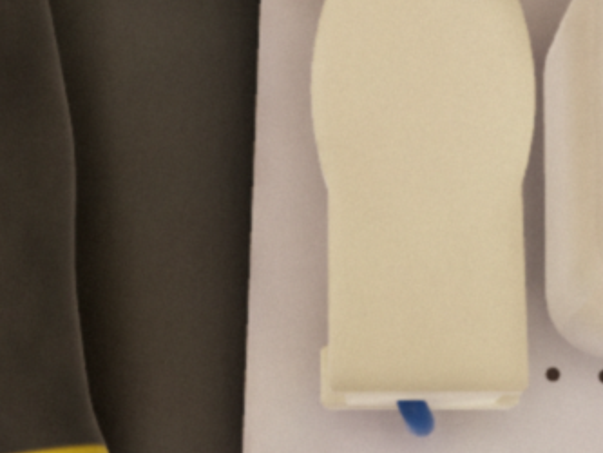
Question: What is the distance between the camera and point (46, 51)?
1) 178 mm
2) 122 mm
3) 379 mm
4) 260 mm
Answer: 1)

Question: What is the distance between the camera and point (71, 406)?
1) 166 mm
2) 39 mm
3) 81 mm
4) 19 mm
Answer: 1)

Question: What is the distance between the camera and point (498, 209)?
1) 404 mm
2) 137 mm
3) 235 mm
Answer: 2)

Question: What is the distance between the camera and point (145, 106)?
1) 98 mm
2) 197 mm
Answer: 2)

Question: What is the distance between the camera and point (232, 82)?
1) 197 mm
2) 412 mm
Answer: 1)

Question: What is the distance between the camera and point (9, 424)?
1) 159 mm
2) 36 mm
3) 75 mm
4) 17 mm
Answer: 1)

